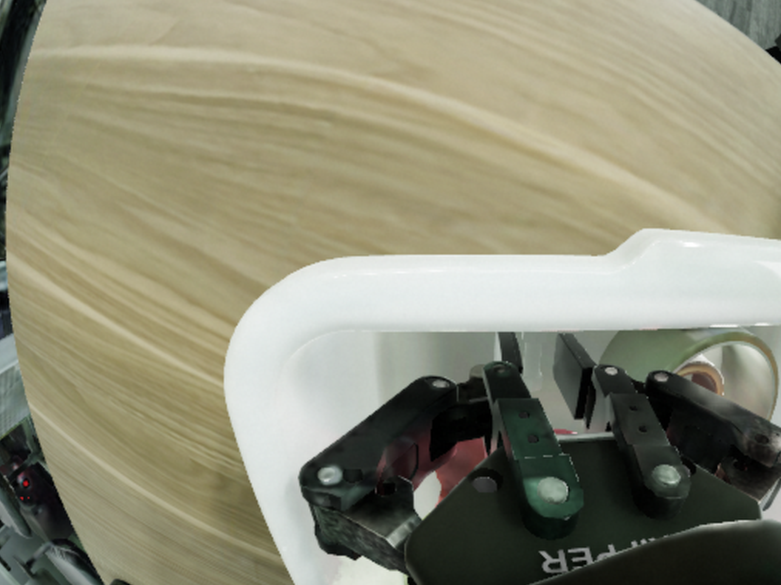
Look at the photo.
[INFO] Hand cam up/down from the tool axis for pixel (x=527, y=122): Up
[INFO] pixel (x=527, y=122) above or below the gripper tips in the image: Above
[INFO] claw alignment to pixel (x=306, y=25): 4.0 inches left, 5.9 inches up
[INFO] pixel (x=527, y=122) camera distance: 5.9 inches
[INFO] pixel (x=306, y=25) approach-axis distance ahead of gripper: 0.4 inches
